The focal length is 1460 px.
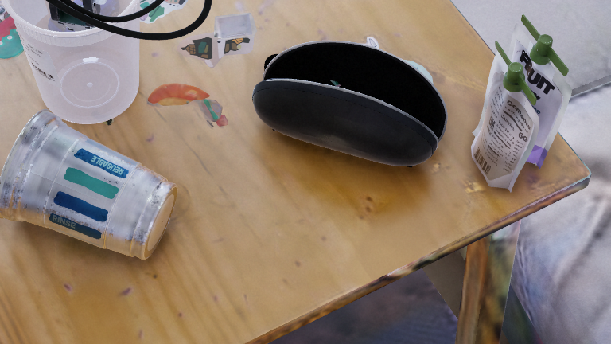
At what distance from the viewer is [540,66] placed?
117.1 centimetres

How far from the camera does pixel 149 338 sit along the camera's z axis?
1.142m

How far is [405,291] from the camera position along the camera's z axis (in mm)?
1788

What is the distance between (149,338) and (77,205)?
11.8 centimetres

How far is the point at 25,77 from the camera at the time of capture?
1289mm

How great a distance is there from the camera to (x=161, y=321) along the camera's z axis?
1151mm

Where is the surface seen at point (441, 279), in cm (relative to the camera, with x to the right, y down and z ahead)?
(21.2, 16.7, 226.3)

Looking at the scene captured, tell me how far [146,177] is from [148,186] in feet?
0.034

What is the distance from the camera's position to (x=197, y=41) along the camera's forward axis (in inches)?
51.79

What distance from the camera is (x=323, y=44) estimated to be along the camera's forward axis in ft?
4.072

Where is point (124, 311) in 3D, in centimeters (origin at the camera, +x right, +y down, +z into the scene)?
(-14.4, 11.1, 115.5)

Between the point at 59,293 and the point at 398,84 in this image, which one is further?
the point at 398,84

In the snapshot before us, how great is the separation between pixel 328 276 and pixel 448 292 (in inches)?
43.18

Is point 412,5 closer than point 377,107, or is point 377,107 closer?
point 377,107

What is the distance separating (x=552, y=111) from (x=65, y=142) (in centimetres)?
39.2

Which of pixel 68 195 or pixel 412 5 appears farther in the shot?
pixel 412 5

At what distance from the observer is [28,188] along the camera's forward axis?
3.730ft
